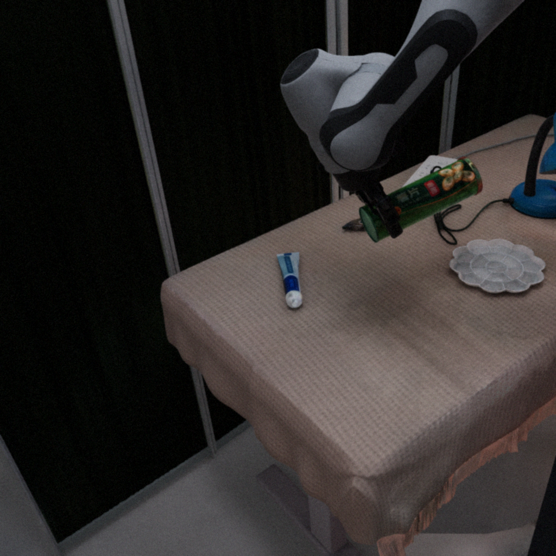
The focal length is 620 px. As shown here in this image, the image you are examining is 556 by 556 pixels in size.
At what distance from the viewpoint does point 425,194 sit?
3.493ft

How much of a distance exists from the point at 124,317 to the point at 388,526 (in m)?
0.74

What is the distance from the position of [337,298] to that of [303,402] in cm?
26.8

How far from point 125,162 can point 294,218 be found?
1.780 feet

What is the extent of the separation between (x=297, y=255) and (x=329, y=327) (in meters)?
0.23

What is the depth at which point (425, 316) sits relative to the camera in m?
1.12

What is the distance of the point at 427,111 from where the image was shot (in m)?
1.89

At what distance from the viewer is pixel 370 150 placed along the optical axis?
0.81 m

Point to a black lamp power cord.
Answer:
(439, 225)

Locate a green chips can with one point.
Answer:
[421,203]

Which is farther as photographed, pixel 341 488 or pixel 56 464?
pixel 56 464

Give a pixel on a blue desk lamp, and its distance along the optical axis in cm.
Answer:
[532,194], 137.8 cm

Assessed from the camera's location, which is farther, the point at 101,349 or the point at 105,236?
the point at 101,349

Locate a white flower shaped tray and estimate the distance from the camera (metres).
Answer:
(473, 265), 1.232 metres

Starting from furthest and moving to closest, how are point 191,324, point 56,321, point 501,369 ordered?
point 56,321 > point 191,324 > point 501,369

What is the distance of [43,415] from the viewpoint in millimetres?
1371

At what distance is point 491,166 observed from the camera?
61.65 inches

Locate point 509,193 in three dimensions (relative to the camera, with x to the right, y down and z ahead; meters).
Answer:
(0.538, -0.196, 1.453)

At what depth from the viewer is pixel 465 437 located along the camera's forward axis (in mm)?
1002

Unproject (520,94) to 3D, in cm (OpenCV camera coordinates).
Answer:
(73.5, -55.6, 189.1)

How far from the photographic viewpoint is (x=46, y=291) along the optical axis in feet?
4.09
